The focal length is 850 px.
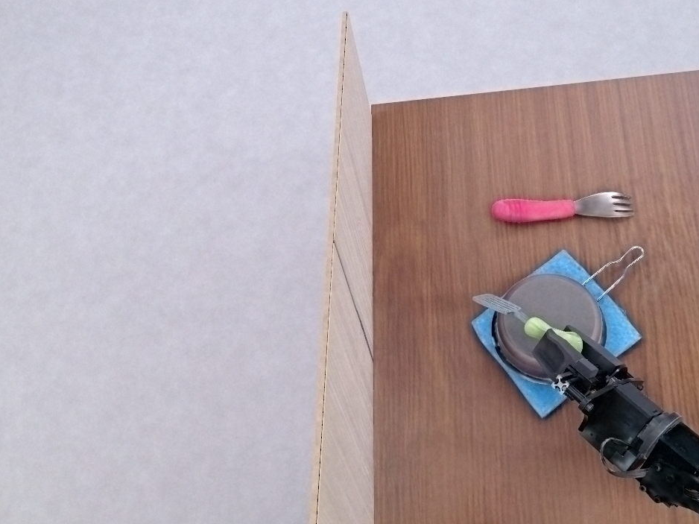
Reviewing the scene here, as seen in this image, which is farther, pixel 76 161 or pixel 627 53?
pixel 76 161

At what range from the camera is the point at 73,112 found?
1.888 m

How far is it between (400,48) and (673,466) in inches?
52.85

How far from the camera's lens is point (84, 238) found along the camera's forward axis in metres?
1.750

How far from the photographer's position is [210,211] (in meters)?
1.717

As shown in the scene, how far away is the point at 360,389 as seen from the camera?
70.3 centimetres

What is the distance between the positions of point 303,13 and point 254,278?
2.077 feet

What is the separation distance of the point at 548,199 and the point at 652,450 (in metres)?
0.285

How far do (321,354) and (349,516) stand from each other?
0.128 m

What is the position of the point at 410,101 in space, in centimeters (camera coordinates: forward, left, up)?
(88.3, -6.4, 16.7)

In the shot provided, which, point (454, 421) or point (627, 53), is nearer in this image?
point (454, 421)

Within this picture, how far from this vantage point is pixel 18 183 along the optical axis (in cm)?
183.9

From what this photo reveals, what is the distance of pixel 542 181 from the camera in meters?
0.818

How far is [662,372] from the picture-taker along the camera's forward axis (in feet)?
2.383

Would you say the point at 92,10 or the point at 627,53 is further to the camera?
the point at 92,10

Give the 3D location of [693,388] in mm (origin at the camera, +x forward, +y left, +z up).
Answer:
(716, -289, -107)

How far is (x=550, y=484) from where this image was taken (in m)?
0.708
